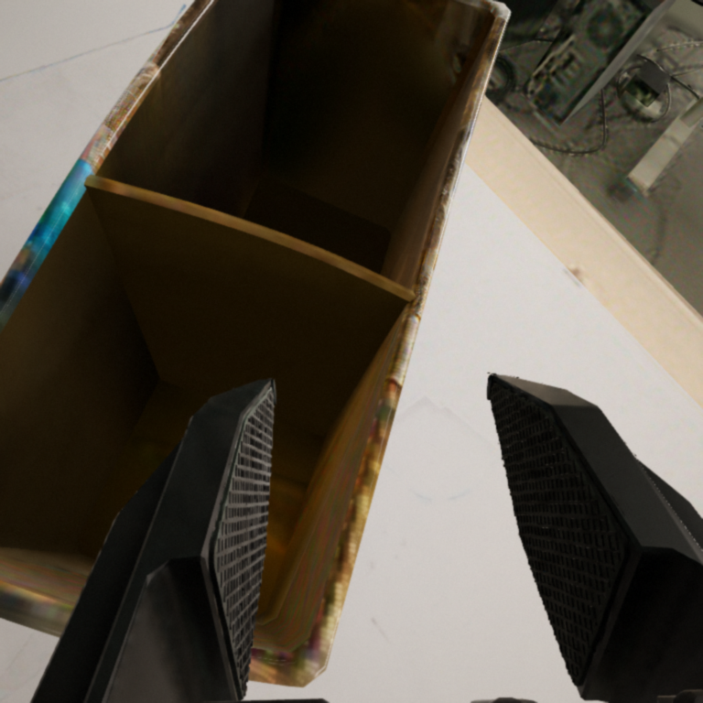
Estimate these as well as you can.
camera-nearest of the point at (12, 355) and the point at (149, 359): The point at (12, 355)
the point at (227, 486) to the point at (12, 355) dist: 10.4 cm
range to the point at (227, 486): 6.4 cm
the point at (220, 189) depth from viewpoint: 26.7 cm
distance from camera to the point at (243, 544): 7.0 cm
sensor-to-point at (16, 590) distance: 10.7 cm
